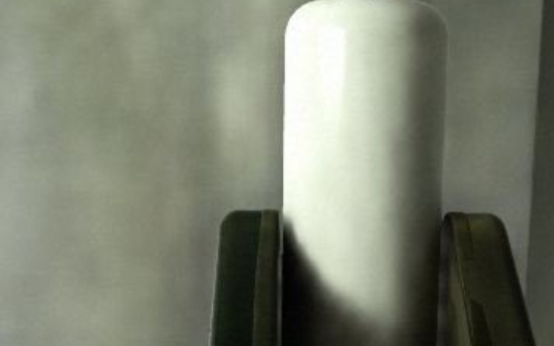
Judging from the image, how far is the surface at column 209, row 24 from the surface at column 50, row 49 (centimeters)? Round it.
2 centimeters.
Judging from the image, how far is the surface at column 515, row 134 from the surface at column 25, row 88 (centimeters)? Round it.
7 centimeters.
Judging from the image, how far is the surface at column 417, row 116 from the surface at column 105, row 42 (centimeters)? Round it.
4 centimeters.
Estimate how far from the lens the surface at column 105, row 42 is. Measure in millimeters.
100 millimeters.
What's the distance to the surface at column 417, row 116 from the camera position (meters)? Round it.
0.08 meters.
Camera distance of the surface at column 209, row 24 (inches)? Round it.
4 inches.
